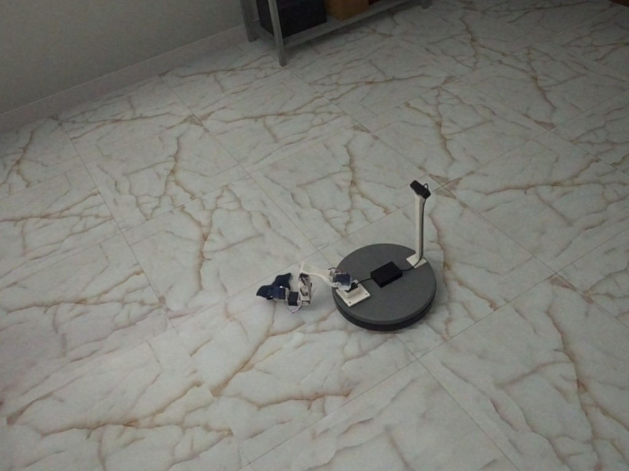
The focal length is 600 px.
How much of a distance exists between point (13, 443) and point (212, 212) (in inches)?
43.93

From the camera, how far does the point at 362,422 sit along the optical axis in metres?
1.751

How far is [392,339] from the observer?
76.59 inches

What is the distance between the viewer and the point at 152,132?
3.009m

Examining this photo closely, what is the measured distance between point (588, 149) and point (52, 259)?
2.261m

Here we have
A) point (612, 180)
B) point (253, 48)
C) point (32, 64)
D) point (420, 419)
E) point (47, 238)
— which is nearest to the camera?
point (420, 419)

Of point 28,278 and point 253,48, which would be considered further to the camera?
point 253,48

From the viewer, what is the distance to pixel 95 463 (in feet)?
5.768

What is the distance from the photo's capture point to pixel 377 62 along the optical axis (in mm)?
3238

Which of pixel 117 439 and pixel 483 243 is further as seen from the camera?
pixel 483 243

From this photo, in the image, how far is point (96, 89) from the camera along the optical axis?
130.18 inches

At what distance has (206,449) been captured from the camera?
1.749 metres

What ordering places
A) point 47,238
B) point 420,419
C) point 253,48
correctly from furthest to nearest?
1. point 253,48
2. point 47,238
3. point 420,419

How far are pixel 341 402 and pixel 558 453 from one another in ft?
2.021

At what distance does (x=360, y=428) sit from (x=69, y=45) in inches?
98.98

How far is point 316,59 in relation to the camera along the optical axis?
3344 millimetres

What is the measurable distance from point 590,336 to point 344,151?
131.3 cm

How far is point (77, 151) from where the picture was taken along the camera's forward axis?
297.2cm

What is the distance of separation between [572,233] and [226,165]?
58.52 inches

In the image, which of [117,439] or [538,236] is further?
[538,236]

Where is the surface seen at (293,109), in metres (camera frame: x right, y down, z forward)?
(-0.104, -0.635, 3.005)

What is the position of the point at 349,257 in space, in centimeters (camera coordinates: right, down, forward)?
(12.5, 7.7, 212.0)

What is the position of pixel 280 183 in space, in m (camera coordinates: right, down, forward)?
(-0.148, -0.225, 2.593)
